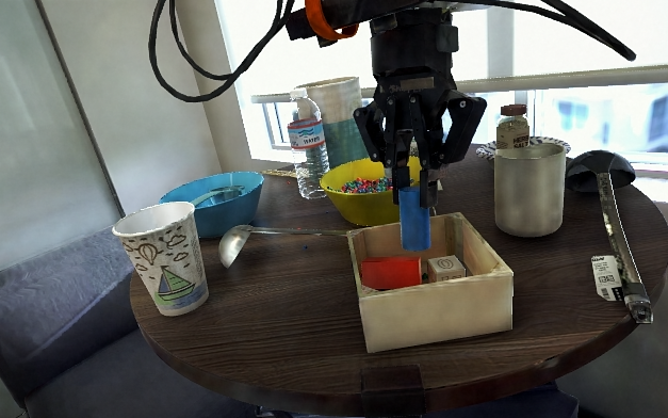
the blue cylinder block at (409, 232) camera distance (mm) ... 390
the spot at (14, 122) → the blue cylinder block at (409, 232) length (mm) ... 1818
farther of the spot at (42, 54) and the spot at (381, 42) ... spot at (42, 54)
true distance the paper cup at (163, 248) to the spot at (13, 367) (mm) ... 1383
the white mug at (535, 180) range from camera (mm) ... 462
